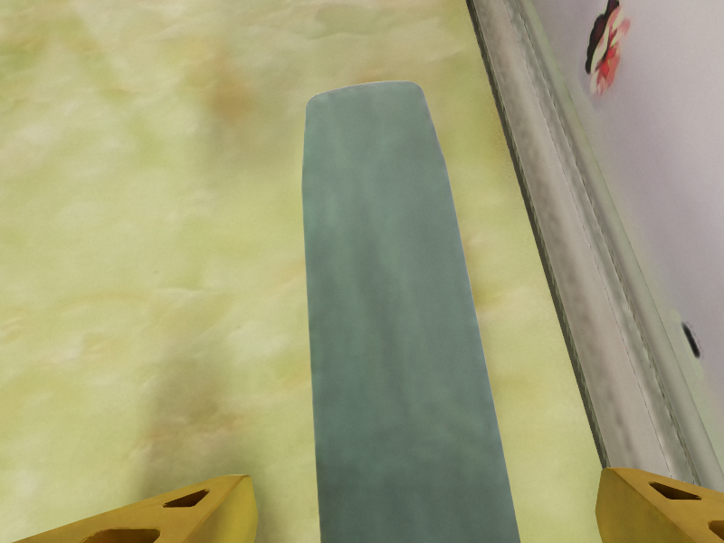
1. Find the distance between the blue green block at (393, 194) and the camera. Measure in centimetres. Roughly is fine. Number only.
9
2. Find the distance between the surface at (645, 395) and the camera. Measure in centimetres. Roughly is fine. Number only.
19
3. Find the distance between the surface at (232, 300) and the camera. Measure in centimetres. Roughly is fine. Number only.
16
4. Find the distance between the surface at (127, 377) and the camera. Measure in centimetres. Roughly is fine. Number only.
15
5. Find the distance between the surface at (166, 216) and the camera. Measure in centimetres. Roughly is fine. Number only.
18
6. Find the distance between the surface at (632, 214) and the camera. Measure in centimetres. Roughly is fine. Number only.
22
